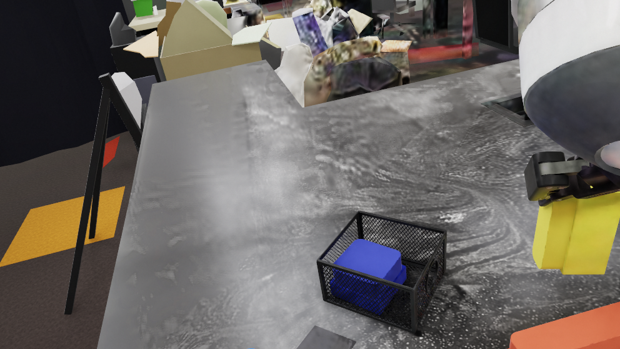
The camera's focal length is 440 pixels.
At what distance from the camera does the spot at pixel column 529, row 32 appear? Give it in inches.
Answer: The camera is 6.5 inches from the spot at pixel column 529, row 32.
How far is the spot at pixel column 281, row 298 to the spot at pixel column 588, row 328? Give it in inches.
Answer: I get 11.9 inches.
Quick one: depth of the spot at pixel column 150, row 219? Give it in inches.
Answer: The spot at pixel column 150, row 219 sits about 27.4 inches away.
Any idea how far the spot at pixel column 529, row 32 is from the spot at pixel column 562, row 153? Give it in inches.
Answer: Straight line: 7.9 inches.
